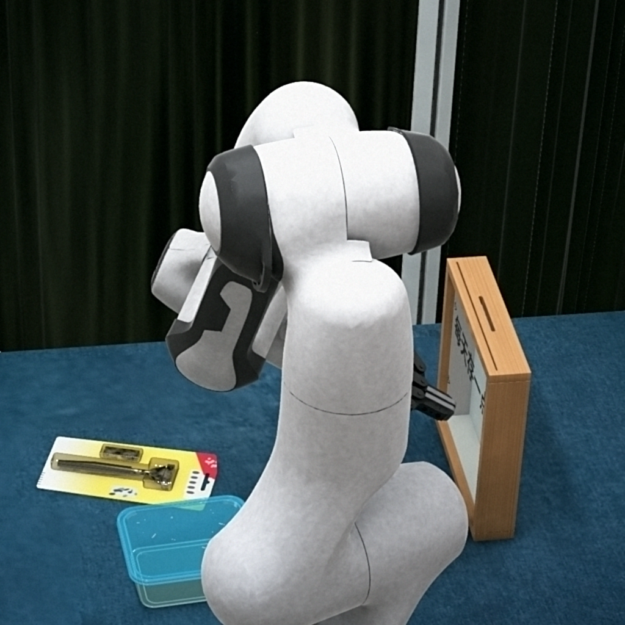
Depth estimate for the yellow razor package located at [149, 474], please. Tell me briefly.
I'd say 2.60 m.
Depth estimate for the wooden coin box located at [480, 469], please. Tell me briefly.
I'd say 2.48 m.
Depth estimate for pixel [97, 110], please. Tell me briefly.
I'd say 2.74 m.
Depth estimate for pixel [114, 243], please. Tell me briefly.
I'd say 2.86 m.
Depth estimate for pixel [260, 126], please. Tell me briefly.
I'd say 1.94 m.
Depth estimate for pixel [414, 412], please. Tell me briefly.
I'd say 2.73 m.
